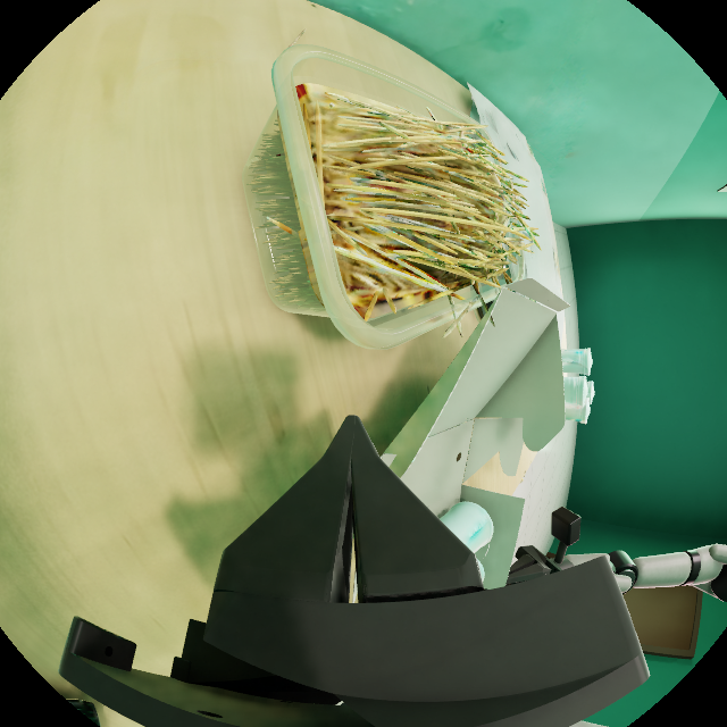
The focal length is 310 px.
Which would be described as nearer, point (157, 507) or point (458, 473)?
point (157, 507)

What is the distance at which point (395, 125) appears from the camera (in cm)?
10.3

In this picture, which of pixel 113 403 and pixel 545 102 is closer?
pixel 113 403

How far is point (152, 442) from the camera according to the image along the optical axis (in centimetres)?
10.7

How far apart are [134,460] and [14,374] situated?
0.065 meters

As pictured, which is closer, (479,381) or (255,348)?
(255,348)

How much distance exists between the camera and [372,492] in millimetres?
62

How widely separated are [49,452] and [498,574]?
36.5 cm

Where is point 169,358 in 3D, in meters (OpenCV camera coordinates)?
(-0.082, -0.002, 0.113)

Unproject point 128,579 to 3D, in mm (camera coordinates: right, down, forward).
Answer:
(-111, 103, 91)

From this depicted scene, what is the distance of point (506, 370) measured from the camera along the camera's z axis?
22.3cm

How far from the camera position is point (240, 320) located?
0.134m

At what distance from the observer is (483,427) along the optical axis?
27.4 cm

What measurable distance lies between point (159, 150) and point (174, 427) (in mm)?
128

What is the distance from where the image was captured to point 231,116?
0.117 m

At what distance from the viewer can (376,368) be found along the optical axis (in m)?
0.196

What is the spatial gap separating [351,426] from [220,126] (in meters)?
0.159
